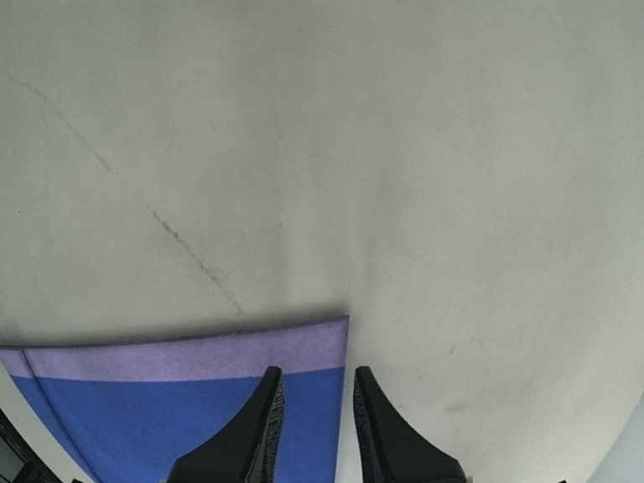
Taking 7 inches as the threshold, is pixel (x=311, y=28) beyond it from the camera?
No.
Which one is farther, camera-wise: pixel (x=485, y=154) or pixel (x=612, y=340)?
Pixel (x=612, y=340).
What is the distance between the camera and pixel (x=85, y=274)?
5.7 inches.
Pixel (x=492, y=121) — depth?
4.6 inches.
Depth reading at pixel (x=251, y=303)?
5.8 inches.
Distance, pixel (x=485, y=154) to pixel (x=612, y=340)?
6.8 inches.
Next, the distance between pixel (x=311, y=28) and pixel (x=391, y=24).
1.2 inches.
